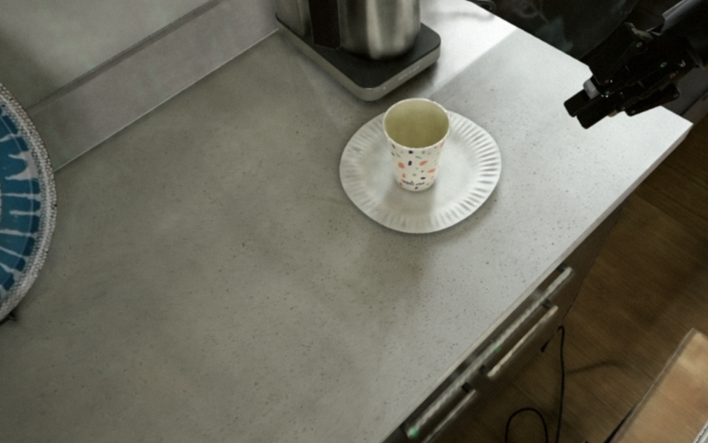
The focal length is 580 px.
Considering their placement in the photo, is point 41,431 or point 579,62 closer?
point 41,431

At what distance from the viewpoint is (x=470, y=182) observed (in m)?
0.821

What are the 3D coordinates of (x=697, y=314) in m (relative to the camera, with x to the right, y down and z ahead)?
(0.973, 0.264, 1.637)

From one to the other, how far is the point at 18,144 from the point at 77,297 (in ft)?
0.695

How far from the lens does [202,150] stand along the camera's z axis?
90.0cm

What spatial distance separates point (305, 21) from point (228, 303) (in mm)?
478

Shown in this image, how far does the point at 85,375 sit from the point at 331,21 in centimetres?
57.2

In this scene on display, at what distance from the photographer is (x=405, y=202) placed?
0.816 meters

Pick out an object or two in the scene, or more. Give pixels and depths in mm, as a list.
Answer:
- cup (418, 156): 744 mm

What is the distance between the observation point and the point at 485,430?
4.961ft

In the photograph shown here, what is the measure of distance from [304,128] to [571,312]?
1117mm

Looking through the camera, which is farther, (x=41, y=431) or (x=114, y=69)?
(x=114, y=69)

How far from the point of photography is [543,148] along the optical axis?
2.790ft

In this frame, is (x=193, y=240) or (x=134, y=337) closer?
(x=134, y=337)

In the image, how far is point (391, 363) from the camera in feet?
2.268

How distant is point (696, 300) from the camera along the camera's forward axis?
65.34 inches

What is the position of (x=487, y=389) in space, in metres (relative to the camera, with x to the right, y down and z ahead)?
(0.282, 0.354, 1.223)

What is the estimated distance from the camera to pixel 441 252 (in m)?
0.768
